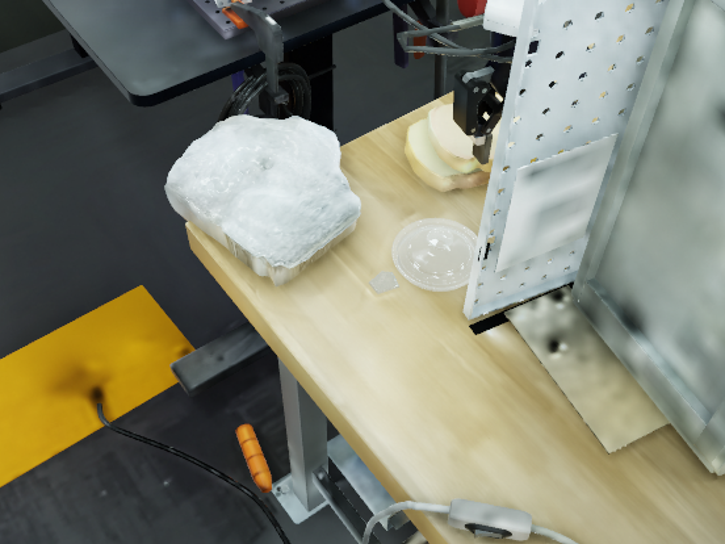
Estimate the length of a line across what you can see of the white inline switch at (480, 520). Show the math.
Actual size ≈ 6.4 cm
Endpoints: (449, 514), (530, 530)
Apparent size = √((530 - 449)² + (530 - 514)²) = 83 px
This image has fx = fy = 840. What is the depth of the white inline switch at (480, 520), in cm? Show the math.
Distance from the camera = focal length · actual size / apparent size = 840 · 6.4 / 83 = 64.8 cm
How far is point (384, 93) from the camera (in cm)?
215.1
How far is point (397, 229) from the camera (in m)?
0.876
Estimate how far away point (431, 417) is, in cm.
74.1
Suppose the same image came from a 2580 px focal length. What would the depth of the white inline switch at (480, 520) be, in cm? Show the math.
Distance from the camera = focal length · actual size / apparent size = 2580 · 6.4 / 83 = 198.9 cm
